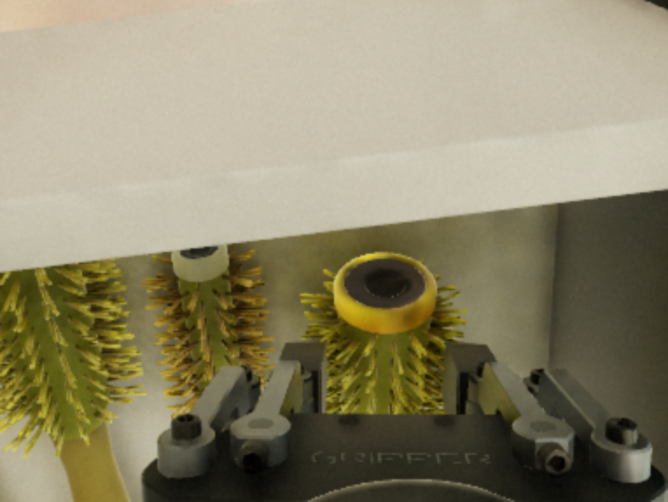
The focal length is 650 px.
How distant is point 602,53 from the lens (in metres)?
0.119

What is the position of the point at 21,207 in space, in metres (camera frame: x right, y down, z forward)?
(-0.044, -0.006, 0.094)

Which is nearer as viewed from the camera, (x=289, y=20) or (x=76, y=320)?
(x=289, y=20)

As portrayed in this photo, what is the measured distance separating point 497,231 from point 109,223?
0.168 meters

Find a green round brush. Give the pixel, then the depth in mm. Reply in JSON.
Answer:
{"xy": [369, 357], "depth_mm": 205}

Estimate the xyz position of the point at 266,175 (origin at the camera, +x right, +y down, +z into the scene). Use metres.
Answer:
(-0.010, -0.011, 0.093)

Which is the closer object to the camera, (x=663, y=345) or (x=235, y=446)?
(x=235, y=446)

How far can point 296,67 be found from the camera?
13.2 centimetres

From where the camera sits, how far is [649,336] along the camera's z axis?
17.3 centimetres

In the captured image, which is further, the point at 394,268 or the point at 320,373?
the point at 394,268

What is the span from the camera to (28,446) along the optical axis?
220mm

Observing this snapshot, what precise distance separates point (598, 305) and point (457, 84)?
122 mm

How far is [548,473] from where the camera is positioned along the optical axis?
0.113m

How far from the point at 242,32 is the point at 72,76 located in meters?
0.043

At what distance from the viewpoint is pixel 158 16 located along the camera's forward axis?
19.1 cm

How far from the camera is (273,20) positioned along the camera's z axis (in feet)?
0.561

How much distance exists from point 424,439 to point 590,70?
7.6 cm

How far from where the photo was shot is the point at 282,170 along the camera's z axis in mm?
93
